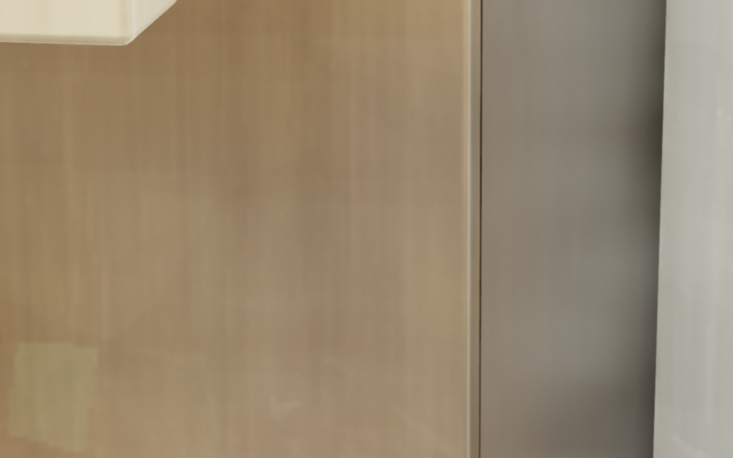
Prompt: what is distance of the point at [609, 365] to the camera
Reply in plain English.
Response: The distance from the camera to the point at [609, 365] is 83.0 cm.

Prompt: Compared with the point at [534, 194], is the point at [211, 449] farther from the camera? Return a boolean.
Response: False

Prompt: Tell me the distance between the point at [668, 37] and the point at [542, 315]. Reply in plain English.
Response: The point at [668, 37] and the point at [542, 315] sit about 48.5 cm from each other.

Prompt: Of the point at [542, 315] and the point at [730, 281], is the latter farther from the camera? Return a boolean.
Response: True

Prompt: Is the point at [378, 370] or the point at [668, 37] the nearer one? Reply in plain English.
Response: Looking at the point at [378, 370] and the point at [668, 37], the camera sits closer to the point at [378, 370].

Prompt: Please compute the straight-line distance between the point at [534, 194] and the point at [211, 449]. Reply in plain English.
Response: distance from the point at [534, 194] to the point at [211, 449] is roughly 12.4 cm

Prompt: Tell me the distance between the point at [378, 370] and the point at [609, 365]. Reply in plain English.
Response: The point at [609, 365] lies at a distance from the point at [378, 370] of about 37.1 cm.

